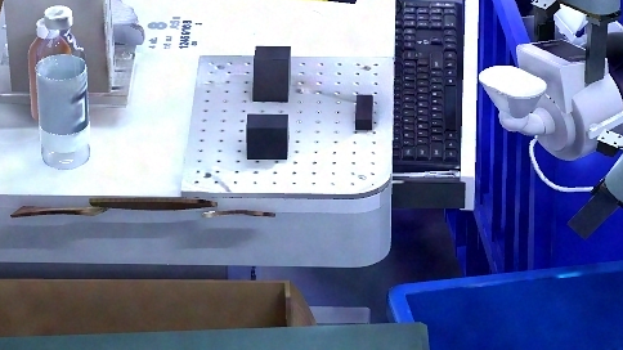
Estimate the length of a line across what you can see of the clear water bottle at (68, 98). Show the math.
True size ≈ 6.3 cm
Edges: (37, 100), (87, 97)
Size in the image = sqrt((87 - 37)^2 + (100 - 97)^2) = 50 px
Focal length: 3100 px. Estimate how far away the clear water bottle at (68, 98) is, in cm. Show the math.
Distance = focal length * true size / size in the image = 3100 * 6.3 / 50 = 390.6 cm
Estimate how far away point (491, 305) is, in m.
3.966
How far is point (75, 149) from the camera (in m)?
3.949
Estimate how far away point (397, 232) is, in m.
5.242
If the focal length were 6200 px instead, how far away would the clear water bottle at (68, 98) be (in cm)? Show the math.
Distance = focal length * true size / size in the image = 6200 * 6.3 / 50 = 781.2 cm
